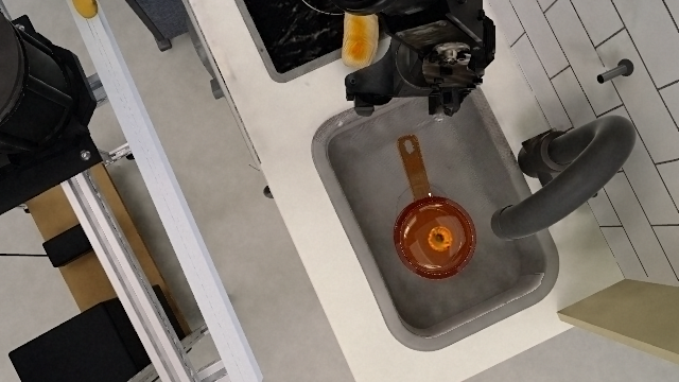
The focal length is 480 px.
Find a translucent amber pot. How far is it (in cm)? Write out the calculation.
Location: (418, 190)
Edge pixels: (405, 135), (422, 198)
Apparent size = sqrt((422 - 405)**2 + (198 - 135)**2) = 65 px
Real size ~ 6.8 cm
Distance from the camera = focal length * real size / apparent size = 480 * 6.8 / 65 = 50.2 cm
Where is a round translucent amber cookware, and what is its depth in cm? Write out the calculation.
Location: (433, 238)
Edge pixels: (435, 196), (435, 279)
Apparent size = 279 - 196 = 83 px
Real size ~ 8.5 cm
Distance from the camera = focal length * real size / apparent size = 480 * 8.5 / 83 = 49.2 cm
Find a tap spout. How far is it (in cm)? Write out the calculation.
Location: (591, 163)
Edge pixels: (501, 239), (624, 116)
Apparent size = sqrt((624 - 501)**2 + (239 - 116)**2) = 174 px
Real size ~ 11.4 cm
Distance from the camera = focal length * real size / apparent size = 480 * 11.4 / 174 = 31.4 cm
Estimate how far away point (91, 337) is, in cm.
76.6
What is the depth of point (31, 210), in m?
1.04
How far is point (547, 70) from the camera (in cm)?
43.4
